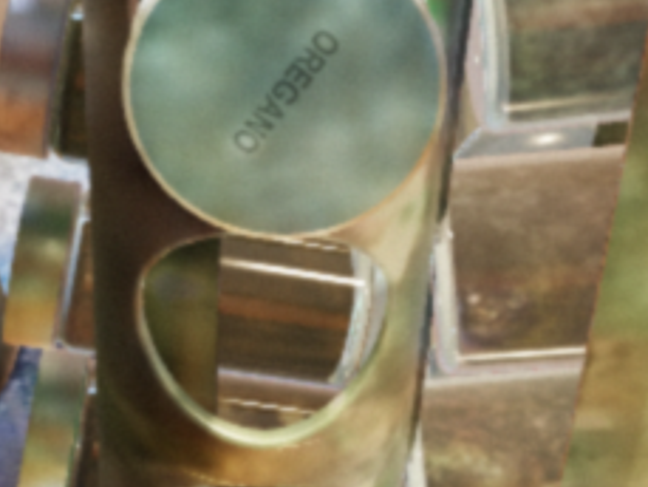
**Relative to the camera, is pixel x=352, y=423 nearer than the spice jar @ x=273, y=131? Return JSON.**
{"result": false}

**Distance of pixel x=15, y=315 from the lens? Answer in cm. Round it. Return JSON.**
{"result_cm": 32}

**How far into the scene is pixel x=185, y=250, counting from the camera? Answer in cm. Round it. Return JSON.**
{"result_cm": 30}

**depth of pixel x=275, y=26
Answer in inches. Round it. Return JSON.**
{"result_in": 7}

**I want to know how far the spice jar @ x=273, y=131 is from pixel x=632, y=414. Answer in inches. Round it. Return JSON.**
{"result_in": 4}

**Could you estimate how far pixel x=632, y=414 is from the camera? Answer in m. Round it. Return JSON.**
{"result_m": 0.24}

